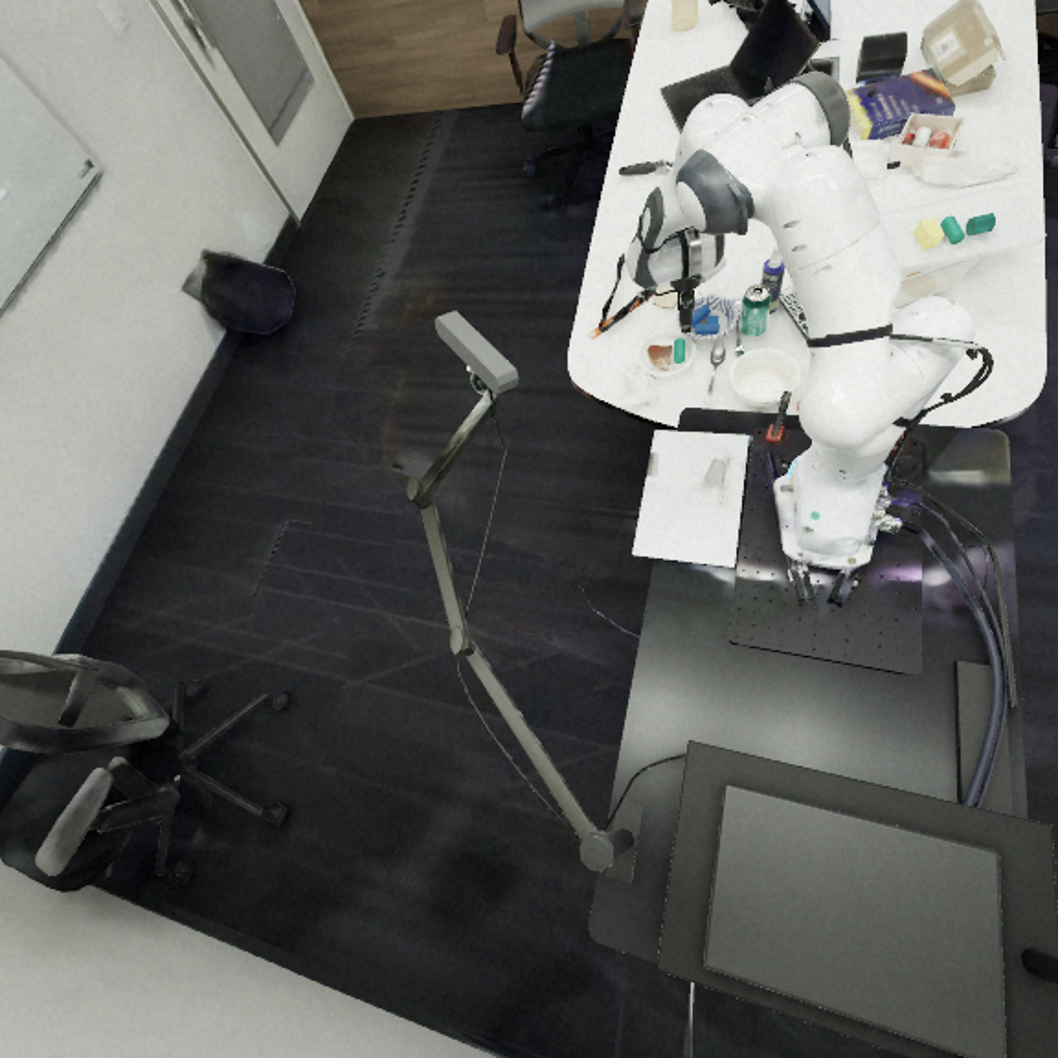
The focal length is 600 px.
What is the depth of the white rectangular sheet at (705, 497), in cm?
117.5
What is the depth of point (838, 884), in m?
0.819
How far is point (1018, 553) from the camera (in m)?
1.855
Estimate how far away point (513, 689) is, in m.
2.042
